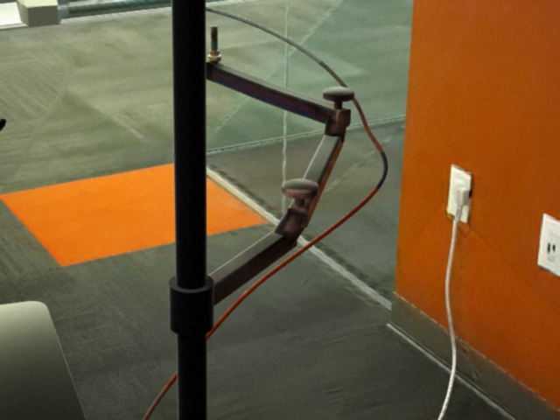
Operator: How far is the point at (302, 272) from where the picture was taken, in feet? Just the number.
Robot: 11.0
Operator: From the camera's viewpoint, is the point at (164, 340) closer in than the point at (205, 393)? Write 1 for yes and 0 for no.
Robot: 0
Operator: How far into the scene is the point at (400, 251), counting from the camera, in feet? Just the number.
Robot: 9.9
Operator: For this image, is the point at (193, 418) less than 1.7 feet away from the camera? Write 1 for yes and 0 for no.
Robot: 0
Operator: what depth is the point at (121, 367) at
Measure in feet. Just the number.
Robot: 9.4
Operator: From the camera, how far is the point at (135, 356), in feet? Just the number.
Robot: 9.6
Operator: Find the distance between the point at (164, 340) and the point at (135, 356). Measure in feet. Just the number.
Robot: 0.3
